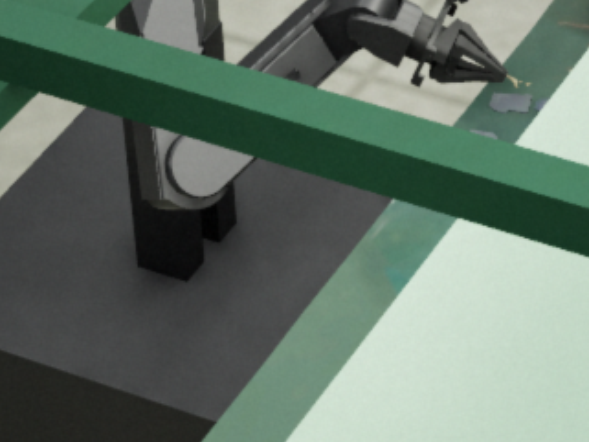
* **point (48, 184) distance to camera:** 4.09 metres
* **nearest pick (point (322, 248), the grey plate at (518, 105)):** the grey plate at (518, 105)
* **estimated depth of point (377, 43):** 3.35 metres
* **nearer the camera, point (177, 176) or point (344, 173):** point (344, 173)
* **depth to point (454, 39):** 3.33 metres
